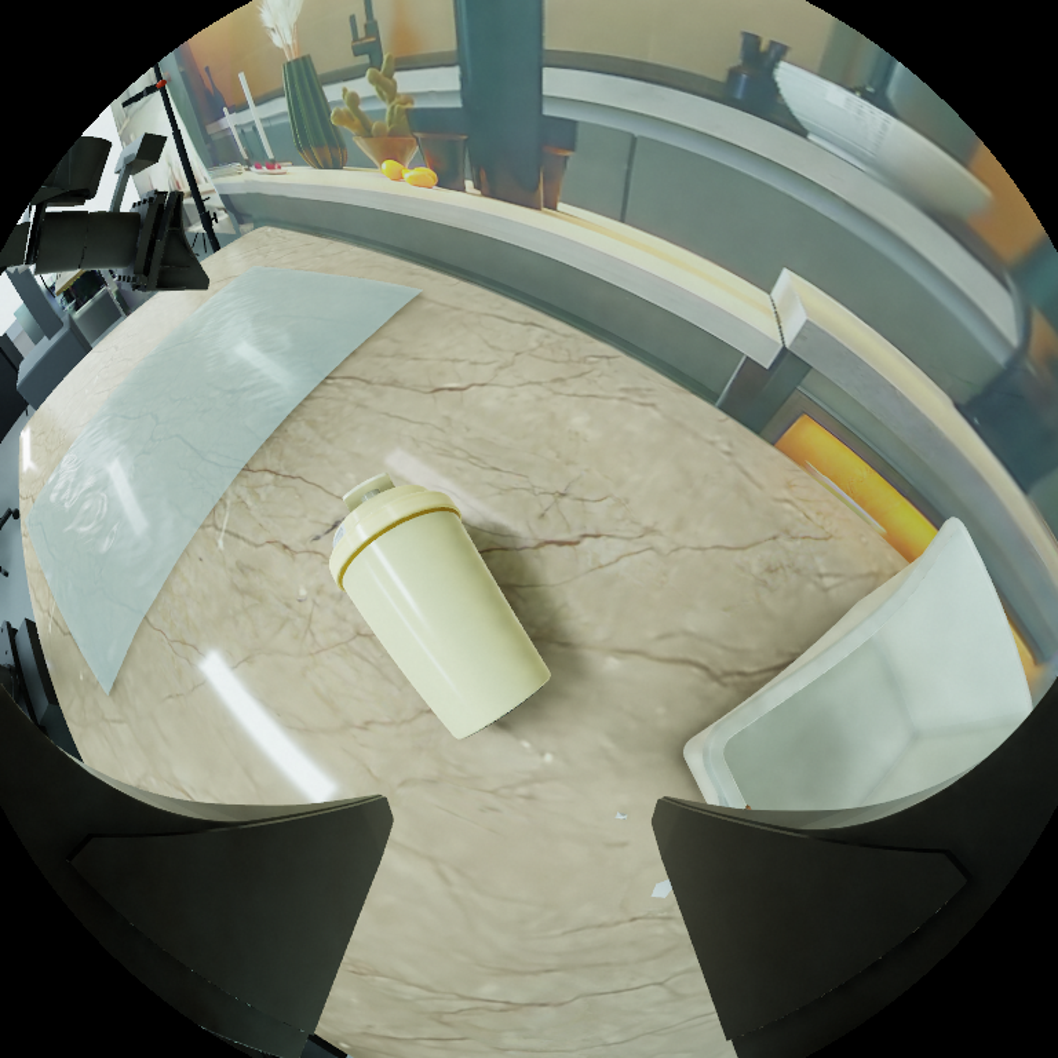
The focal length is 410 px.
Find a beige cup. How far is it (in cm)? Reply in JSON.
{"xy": [448, 621], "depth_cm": 20.0}
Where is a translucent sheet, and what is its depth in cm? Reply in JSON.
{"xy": [219, 361], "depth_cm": 38.4}
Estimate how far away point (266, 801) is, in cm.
20.3
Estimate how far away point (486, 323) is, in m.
0.423
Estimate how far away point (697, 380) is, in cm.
38.3
